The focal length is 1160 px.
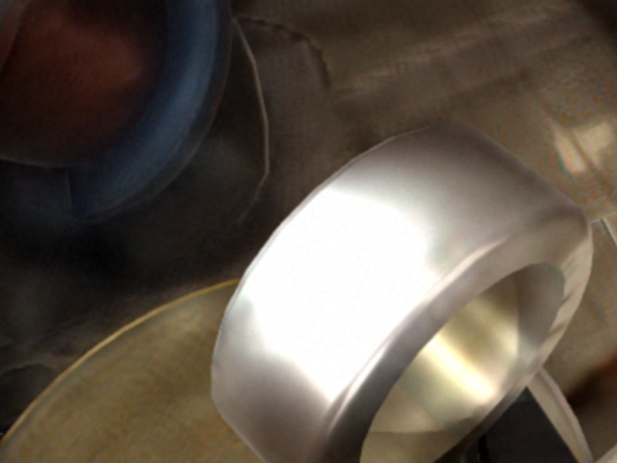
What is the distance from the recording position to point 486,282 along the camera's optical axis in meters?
0.062

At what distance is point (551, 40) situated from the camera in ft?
1.771

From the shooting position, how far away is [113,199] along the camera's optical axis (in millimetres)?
507

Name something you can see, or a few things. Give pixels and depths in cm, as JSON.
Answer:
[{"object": "silver metal ring", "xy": [365, 297], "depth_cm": 5.9}]

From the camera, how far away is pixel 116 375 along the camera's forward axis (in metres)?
0.213

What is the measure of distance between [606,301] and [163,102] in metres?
0.203

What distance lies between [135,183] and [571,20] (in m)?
0.218

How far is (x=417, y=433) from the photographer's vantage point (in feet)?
0.248

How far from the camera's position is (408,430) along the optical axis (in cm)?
7.6

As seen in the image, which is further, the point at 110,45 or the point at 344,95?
the point at 344,95

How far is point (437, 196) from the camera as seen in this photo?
0.202 feet

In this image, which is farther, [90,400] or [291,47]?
[291,47]

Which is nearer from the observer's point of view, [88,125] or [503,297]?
[503,297]

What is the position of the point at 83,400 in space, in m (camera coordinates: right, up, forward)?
(-0.040, -0.030, 0.211)

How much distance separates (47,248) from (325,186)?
46.8 cm

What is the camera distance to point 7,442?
0.662 ft

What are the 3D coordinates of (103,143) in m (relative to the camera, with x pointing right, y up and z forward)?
(-0.087, 0.038, 0.503)
